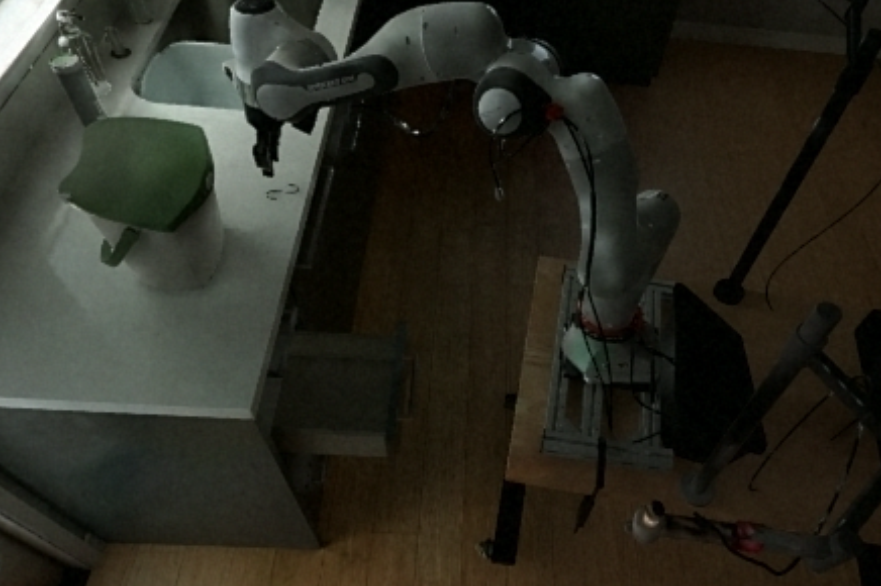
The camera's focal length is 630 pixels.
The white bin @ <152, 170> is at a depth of 1.09m.
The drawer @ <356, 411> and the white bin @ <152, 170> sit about 0.65m from each other.
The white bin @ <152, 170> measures 0.24m across.
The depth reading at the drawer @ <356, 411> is 1.47m.
